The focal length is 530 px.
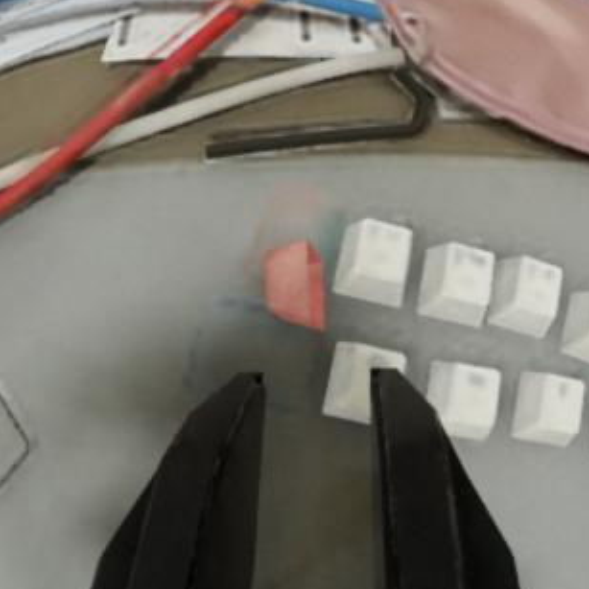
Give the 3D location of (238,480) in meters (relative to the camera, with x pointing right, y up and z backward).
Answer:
(-0.008, -0.026, -0.072)

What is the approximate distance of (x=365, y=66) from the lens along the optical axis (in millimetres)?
145

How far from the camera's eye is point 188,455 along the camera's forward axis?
0.215 ft

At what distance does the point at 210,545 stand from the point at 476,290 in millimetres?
93

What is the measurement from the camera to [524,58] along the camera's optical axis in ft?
0.474

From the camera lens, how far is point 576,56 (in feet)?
0.483

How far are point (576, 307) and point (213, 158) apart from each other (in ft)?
0.352

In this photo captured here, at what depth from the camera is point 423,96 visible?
0.145m

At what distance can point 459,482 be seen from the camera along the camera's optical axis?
0.064 meters

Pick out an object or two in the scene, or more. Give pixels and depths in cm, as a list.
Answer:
- red keycap (282, 269): 11.9 cm

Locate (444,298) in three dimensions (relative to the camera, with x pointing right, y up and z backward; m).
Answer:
(0.036, -0.001, -0.126)

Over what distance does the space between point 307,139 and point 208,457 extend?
97 mm

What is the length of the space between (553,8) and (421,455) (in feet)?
0.547

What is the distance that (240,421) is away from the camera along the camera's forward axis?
0.077m

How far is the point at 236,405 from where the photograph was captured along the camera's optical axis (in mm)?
80

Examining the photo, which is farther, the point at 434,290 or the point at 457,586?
the point at 434,290

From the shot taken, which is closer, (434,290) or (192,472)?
(192,472)
